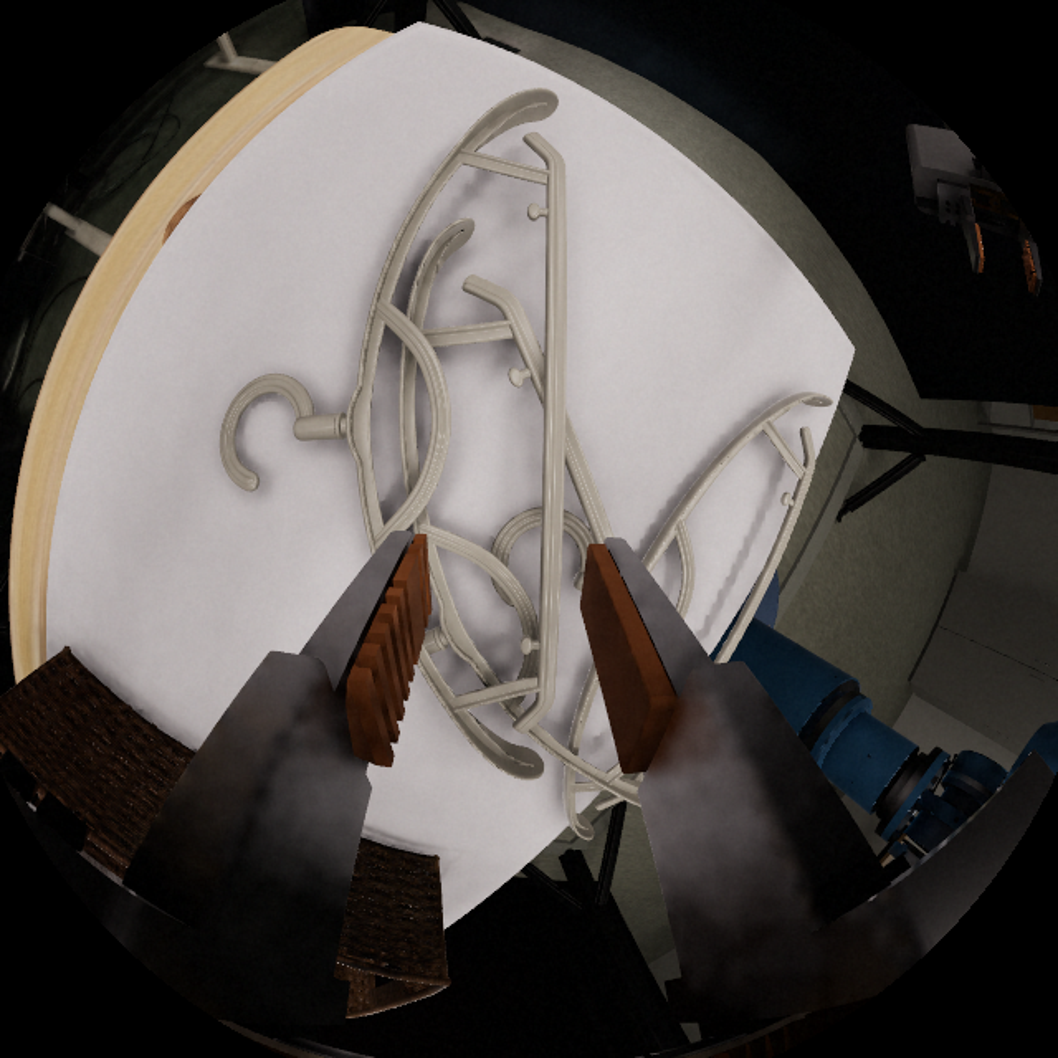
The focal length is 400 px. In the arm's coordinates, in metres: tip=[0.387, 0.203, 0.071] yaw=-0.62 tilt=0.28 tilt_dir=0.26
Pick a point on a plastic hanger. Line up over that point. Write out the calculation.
Plastic hanger: pixel (543, 100)
Going straight down, the gripper lands at: (457, 490)
Error right in the image ≈ 0.027 m
Error up in the image ≈ 0.237 m
Image right, in the arm's axes = (cos(yaw), sin(yaw)) = (cos(-0.62), sin(-0.62)) = (0.814, -0.581)
Image up, in the arm's axes = (-sin(yaw), cos(yaw)) = (0.581, 0.814)
Move = error right × image right + error up × image up = 0.027 × (0.814, -0.581) + 0.237 × (0.581, 0.814) = (0.160, 0.177) m
Goal = tip + move = (0.387, 0.203) + (0.160, 0.177) = (0.547, 0.380) m
Length of the move = √(0.160² + 0.177²) = 0.239 m
Already lined up (within 0.02 m)? 0.239 ≥ 0.02, so no
